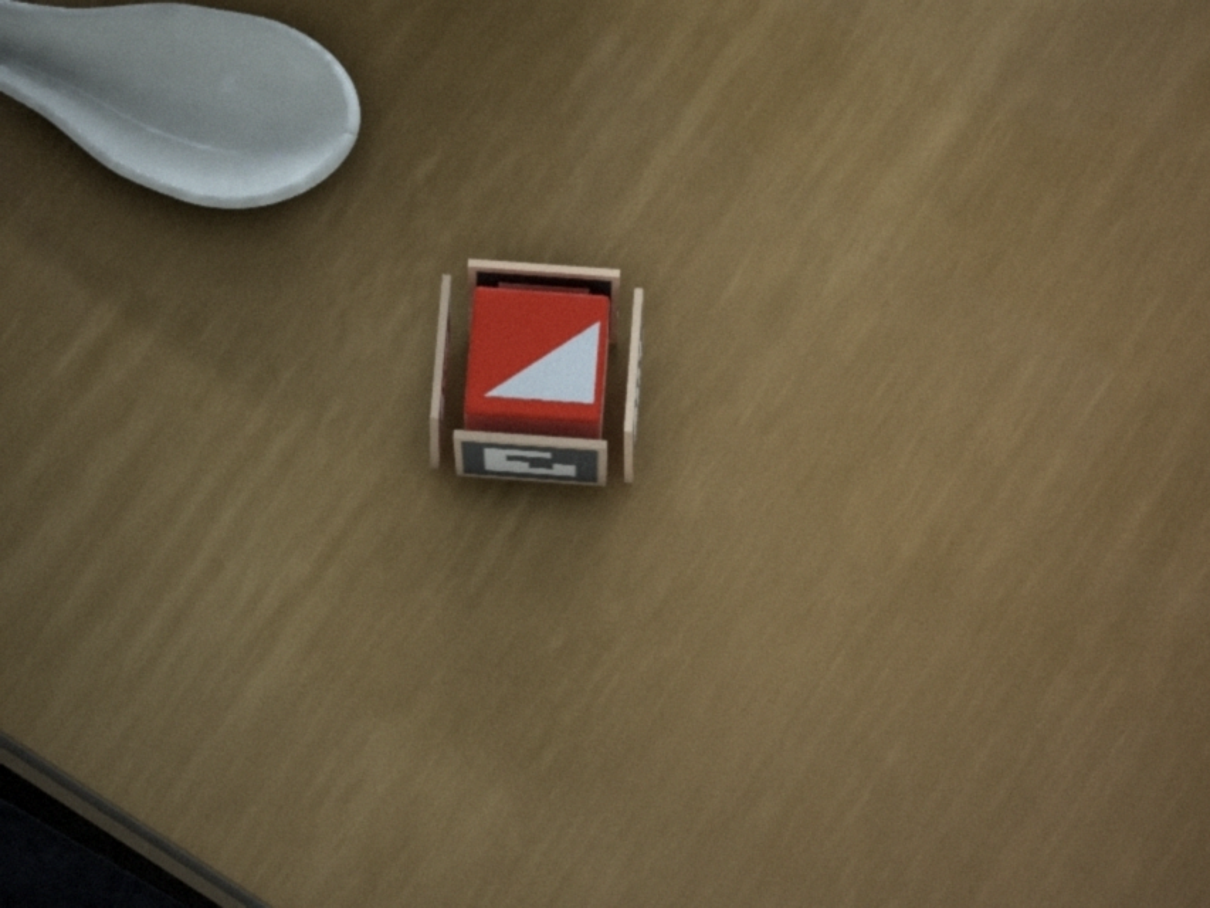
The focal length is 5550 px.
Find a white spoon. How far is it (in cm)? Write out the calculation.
Location: (175, 81)
Opposite edges: (158, 191), (189, 4)
Size in pixels = sqrt((189 - 158)**2 + (191 - 4)**2) = 190 px
Actual size ~ 3.7 cm
Depth = focal length * actual size / size in pixels = 5550 * 3.7 / 190 = 108.1 cm
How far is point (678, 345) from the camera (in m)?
1.05
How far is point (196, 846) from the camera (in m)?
1.02
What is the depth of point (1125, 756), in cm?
102.7
